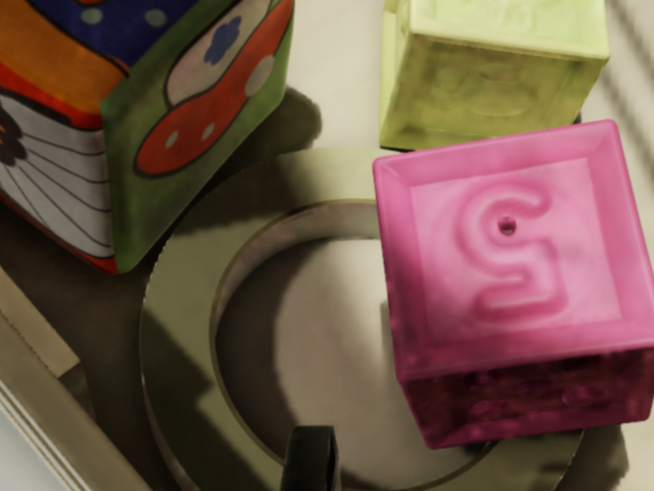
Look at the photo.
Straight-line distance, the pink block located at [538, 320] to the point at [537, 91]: 10 centimeters.
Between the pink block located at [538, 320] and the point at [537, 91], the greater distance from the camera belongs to the point at [537, 91].
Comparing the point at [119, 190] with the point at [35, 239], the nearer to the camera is the point at [119, 190].
